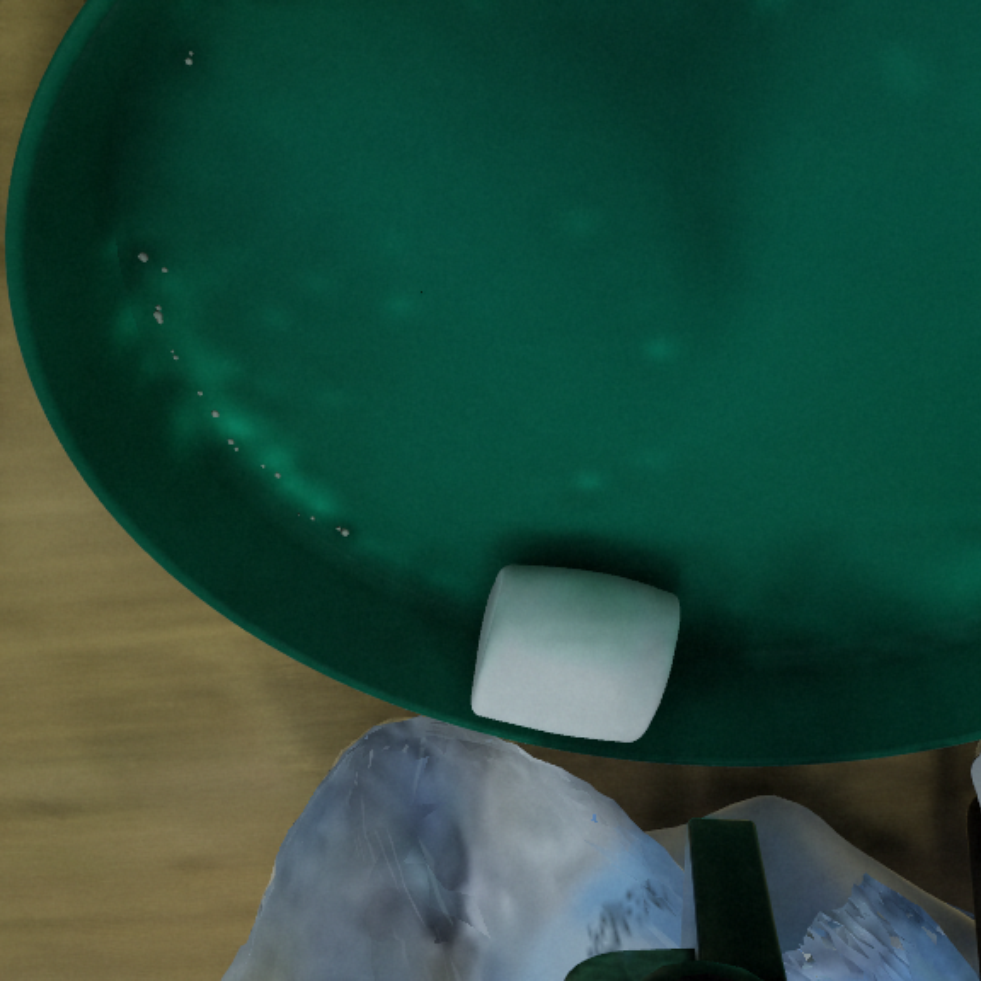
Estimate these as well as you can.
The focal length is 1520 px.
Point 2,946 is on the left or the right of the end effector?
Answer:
left
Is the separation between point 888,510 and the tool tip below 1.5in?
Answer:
no
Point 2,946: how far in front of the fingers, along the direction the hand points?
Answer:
225mm
